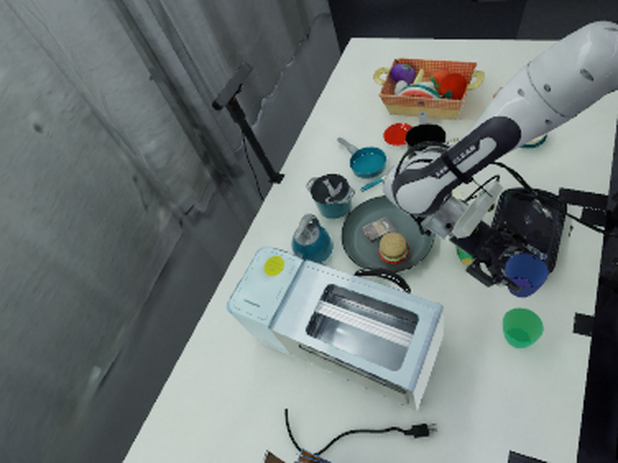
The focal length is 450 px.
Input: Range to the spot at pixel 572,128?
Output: Roughly 51.9 inches.
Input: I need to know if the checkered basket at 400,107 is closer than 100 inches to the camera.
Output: Yes.
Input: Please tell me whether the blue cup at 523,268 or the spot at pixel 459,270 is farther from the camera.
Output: The spot at pixel 459,270.
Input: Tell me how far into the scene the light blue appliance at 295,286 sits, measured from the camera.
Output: Roughly 40.1 inches.
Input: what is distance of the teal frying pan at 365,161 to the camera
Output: Roughly 56.2 inches.
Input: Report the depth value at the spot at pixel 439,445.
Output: Roughly 38.2 inches.
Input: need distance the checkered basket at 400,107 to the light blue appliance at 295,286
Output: Roughly 29.9 inches.
